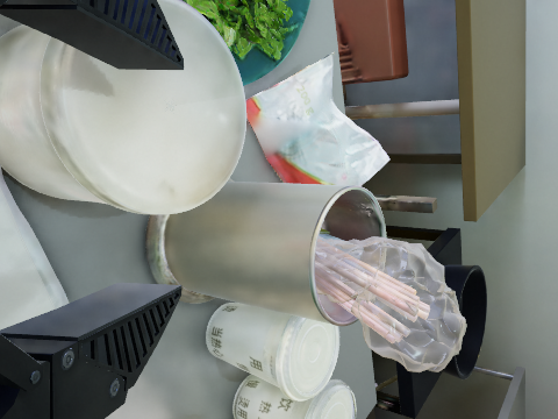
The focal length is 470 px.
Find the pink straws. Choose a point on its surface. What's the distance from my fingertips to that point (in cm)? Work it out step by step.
Where the fingertips would meet: pixel (166, 178), depth ≈ 20.3 cm
Pink straws: pixel (405, 331), depth ≈ 28.6 cm
Ahead = object depth − fingertip depth = 28.6 − 20.3 = 8.3 cm
Right of the fingertips ≈ 11.4 cm
Down from the fingertips ≈ 8.8 cm
Straight-line distance = √(ahead² + right² + down²) = √(8.3² + 11.4² + 8.8²) = 16.6 cm
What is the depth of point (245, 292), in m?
0.335
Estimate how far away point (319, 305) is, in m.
0.299
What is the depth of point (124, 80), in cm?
23.5
